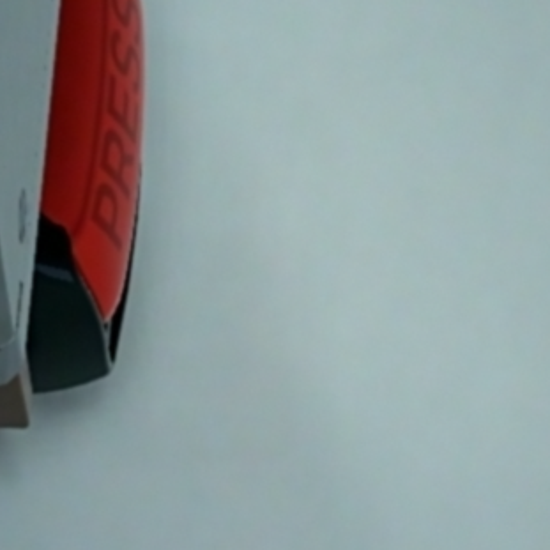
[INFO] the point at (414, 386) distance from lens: 35.6 cm
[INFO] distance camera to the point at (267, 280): 36.3 cm
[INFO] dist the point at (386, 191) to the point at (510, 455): 3.8 cm
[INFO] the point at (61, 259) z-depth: 33.3 cm
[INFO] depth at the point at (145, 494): 34.8 cm
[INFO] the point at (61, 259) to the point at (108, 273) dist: 0.8 cm
